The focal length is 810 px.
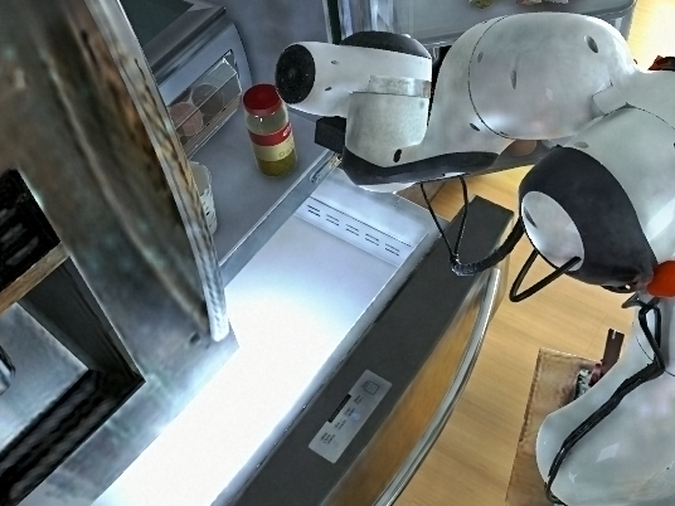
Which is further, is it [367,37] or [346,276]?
[346,276]

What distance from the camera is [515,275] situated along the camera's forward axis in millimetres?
2277

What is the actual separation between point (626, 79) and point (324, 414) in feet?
2.287

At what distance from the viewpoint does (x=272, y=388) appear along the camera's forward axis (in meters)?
1.383

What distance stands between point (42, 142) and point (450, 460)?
4.836 feet

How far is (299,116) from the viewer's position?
1.485 m

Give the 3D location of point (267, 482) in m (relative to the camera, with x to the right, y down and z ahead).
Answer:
(-0.096, 0.315, 1.117)

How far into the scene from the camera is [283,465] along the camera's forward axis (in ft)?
3.706

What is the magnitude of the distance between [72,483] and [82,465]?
2.9 centimetres

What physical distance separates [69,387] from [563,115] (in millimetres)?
733

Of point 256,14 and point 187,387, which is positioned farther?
point 256,14

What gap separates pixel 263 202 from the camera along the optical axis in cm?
137.0

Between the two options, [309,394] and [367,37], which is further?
[309,394]

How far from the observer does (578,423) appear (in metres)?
0.782

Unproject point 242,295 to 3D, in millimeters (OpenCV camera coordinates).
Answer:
(-176, 78, 1508)

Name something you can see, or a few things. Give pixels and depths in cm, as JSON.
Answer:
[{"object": "jar", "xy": [275, 150], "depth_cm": 134.5}]

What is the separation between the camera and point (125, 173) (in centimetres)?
85.6

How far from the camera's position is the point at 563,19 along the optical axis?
635 mm
